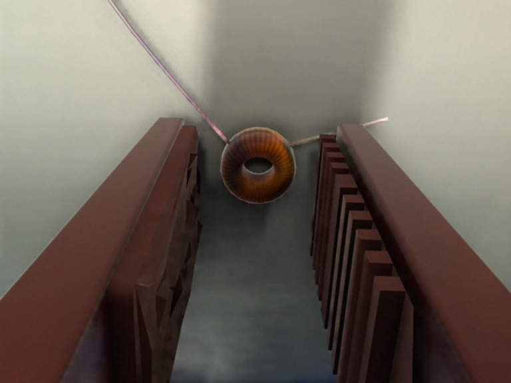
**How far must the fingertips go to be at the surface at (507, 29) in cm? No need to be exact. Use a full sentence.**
The surface at (507, 29) sits 5 centimetres from the gripper's fingertips.

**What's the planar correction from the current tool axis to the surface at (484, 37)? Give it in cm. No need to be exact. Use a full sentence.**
To center the surface at (484, 37) on the tool axis, the gripper moves 3 centimetres right and 2 centimetres up.

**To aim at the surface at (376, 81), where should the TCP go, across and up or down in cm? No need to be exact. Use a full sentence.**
The planar move that aligns the end effector with the surface at (376, 81) is 2 centimetres right and 2 centimetres up.

